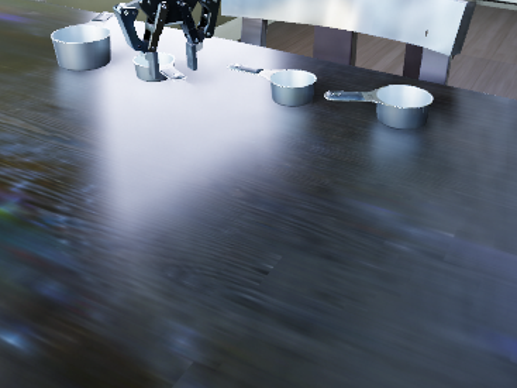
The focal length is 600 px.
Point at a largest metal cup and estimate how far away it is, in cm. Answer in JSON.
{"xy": [95, 48], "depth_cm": 88.9}
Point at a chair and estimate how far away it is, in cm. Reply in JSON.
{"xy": [393, 10], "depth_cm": 97.4}
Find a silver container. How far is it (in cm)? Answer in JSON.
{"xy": [300, 83], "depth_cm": 85.2}
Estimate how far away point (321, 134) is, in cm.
74.1
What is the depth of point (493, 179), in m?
0.659
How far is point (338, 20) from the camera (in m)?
1.033
